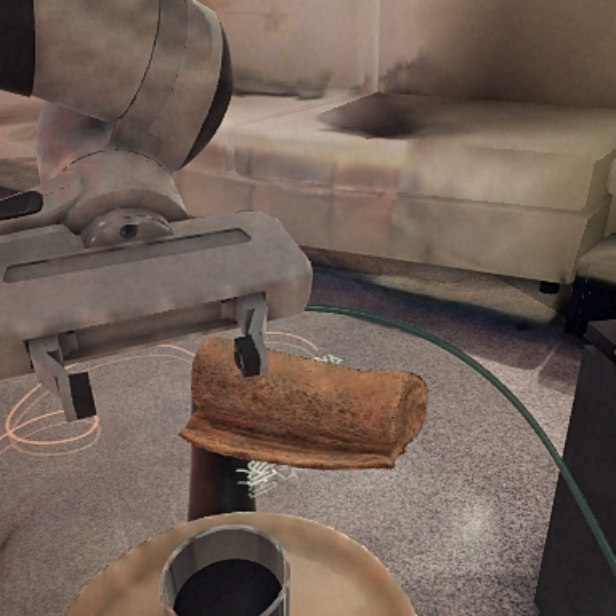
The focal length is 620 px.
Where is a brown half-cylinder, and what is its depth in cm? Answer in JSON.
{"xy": [284, 421], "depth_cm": 49.6}
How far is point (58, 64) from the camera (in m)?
0.359
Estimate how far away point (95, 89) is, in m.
0.378
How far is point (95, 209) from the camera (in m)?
0.373
